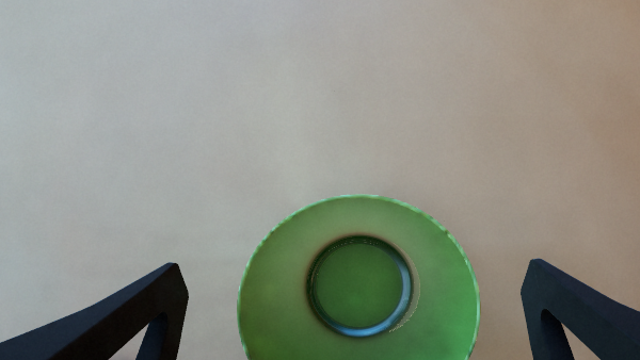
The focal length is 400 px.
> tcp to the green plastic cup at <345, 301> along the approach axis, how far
approx. 6.2 cm
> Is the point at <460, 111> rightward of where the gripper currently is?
yes
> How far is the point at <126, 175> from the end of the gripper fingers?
approx. 19.0 cm
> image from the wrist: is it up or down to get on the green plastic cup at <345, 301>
down
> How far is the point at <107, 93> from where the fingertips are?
approx. 23.0 cm
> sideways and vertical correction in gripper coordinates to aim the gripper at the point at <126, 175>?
left by 14.5 cm, down by 3.8 cm
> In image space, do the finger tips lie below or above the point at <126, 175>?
below
